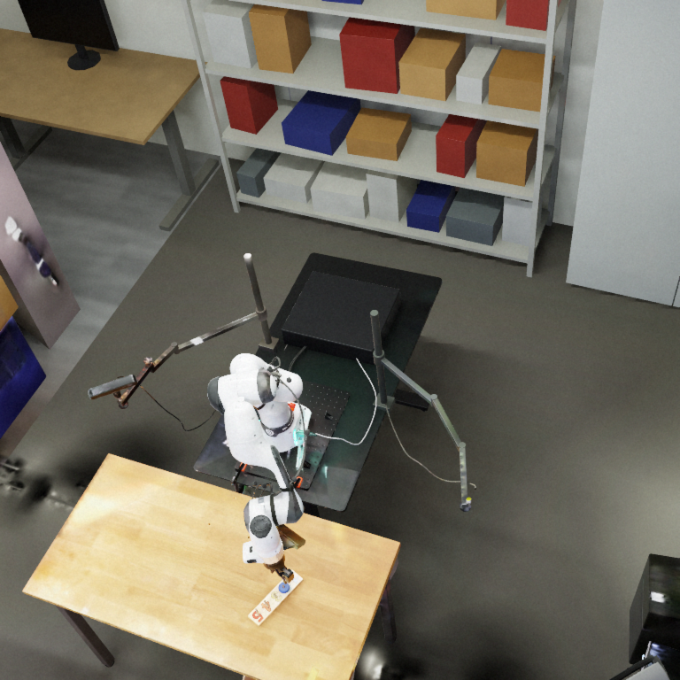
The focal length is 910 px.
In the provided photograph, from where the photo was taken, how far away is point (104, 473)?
3485 millimetres

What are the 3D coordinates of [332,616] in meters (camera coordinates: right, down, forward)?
(-0.025, 0.919, 3.034)

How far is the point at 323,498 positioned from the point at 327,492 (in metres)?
0.025

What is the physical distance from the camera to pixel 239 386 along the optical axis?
9.231 ft

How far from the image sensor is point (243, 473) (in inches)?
134.70

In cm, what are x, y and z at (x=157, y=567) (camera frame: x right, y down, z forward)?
(-64.3, 79.8, 321.2)

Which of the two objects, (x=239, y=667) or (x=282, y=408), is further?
(x=282, y=408)

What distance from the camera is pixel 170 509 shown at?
3355mm

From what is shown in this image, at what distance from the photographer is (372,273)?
401.6cm

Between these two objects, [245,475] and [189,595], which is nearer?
[189,595]

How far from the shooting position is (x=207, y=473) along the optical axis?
3.437 m

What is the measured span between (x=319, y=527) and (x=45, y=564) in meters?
0.986

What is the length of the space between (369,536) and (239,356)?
32.18 inches

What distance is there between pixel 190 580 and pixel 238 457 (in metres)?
0.642

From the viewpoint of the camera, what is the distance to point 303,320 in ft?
12.317

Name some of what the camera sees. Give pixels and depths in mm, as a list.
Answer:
- black box [325,297]: 3821 mm

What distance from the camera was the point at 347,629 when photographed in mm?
3001

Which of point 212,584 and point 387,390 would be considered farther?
point 387,390
